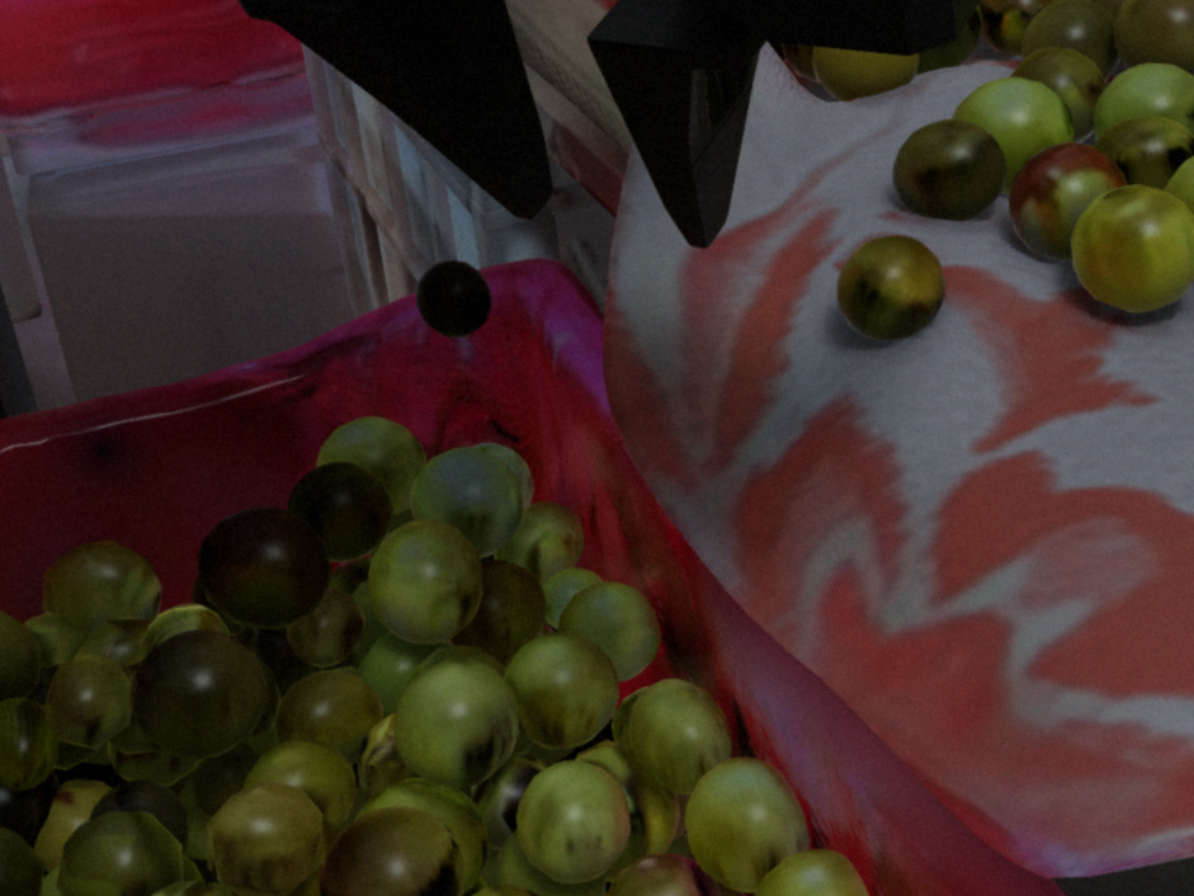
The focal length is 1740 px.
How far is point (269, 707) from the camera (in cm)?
49.1
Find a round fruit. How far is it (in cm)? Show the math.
Location: (896, 295)
Endpoints: (838, 305), (942, 271)
Size in the image = sqrt((942 - 838)^2 + (305 - 271)^2) = 109 px
Actual size ≈ 2.7 cm
Depth = focal length * actual size / size in the image = 1740 * 2.7 / 109 = 43.1 cm
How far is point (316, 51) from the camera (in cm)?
34.2
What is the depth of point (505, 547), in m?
0.537
